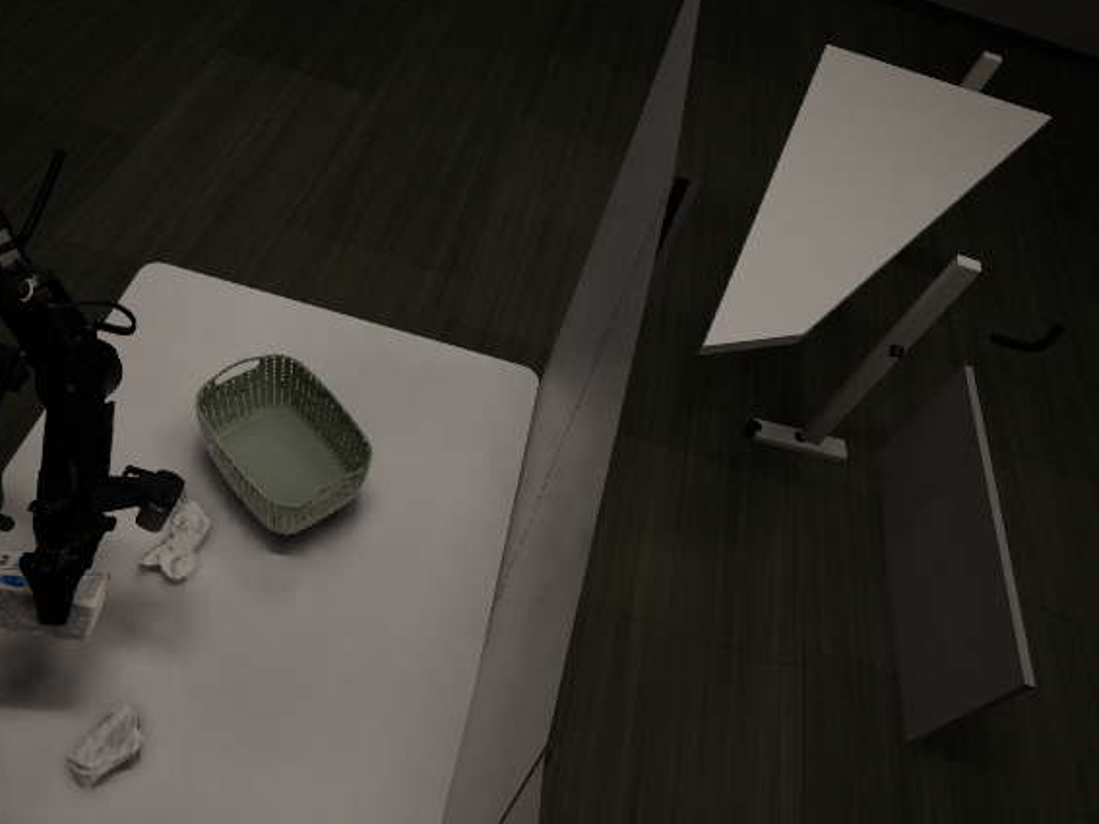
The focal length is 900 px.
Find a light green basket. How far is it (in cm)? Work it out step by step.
Location: (264, 472)
Edge pixels: (225, 478), (337, 399)
Span in the image = sqrt((337 - 225)^2 + (478 - 399)^2) = 137 px
True span ≈ 16.2 cm
Distance = focal length * true span / span in the image = 900 * 16.2 / 137 = 106.4 cm
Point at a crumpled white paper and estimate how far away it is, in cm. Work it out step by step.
Location: (169, 559)
Edge pixels: (162, 569), (201, 508)
Span in the image = sqrt((201 - 162)^2 + (569 - 508)^2) = 72 px
True span ≈ 8.1 cm
Distance = focal length * true span / span in the image = 900 * 8.1 / 72 = 101.2 cm
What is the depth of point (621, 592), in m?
1.993
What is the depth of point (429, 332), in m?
2.347
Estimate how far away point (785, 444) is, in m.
2.346
